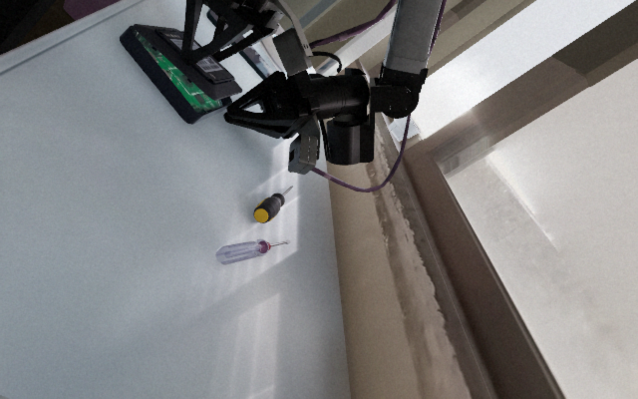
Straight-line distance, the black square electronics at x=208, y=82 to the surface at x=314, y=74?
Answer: About 18.9 cm apart.
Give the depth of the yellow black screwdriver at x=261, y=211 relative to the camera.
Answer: Approximately 42.5 cm.
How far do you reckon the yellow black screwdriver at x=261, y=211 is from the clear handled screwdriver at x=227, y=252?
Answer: Straight line: 9.0 cm.
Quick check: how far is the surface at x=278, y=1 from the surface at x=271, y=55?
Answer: About 47.7 cm apart.
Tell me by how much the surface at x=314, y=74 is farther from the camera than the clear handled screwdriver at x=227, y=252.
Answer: The surface at x=314, y=74 is farther by 23.1 cm.
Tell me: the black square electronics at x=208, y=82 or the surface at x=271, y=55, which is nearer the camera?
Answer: The black square electronics at x=208, y=82 is the nearer one.
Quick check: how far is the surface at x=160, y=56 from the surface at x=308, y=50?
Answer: approx 16.3 cm
